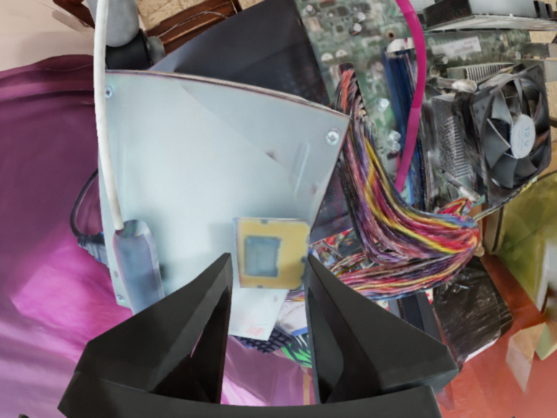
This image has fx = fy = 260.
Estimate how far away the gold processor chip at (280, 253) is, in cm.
10.7
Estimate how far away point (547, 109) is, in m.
0.100
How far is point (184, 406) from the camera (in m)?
0.031
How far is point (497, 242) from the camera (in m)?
0.821
